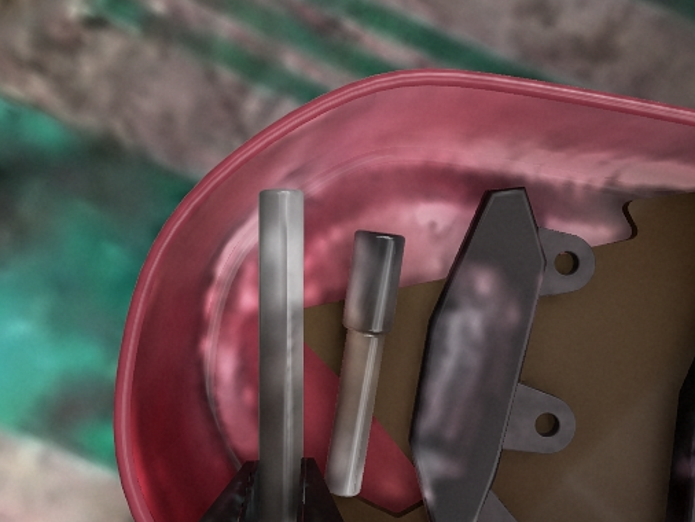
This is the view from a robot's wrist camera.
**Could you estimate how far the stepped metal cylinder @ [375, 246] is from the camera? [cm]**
I'd say 13.6 centimeters.

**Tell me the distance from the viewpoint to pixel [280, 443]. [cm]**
Roughly 9.0 centimeters.

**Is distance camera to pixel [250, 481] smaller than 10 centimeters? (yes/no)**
Yes.

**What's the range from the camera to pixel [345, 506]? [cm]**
14.7 centimeters from the camera.

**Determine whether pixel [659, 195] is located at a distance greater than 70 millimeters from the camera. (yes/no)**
Yes.

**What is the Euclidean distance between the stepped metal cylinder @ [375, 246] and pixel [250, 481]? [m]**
roughly 0.065 meters

